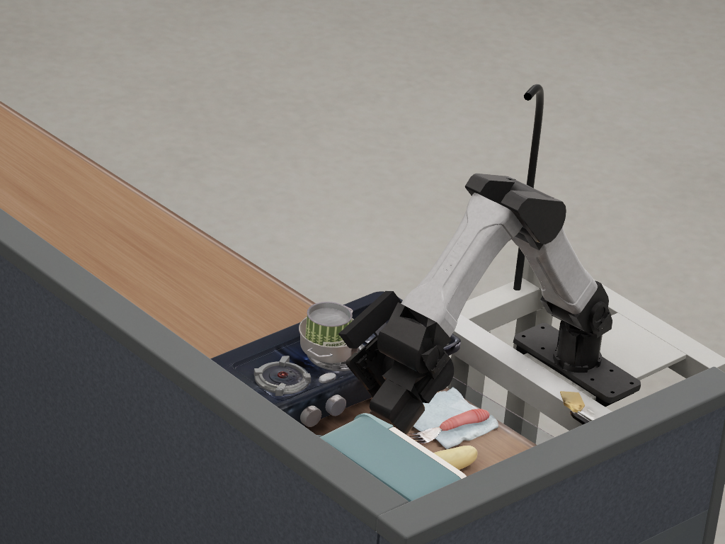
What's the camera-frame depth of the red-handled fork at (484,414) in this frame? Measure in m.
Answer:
3.66
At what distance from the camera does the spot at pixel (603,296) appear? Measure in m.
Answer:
3.71
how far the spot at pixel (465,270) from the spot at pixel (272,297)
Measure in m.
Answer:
0.56
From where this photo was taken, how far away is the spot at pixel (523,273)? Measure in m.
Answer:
4.08
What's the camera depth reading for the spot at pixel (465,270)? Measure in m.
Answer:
3.42
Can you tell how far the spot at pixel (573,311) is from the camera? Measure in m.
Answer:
3.68
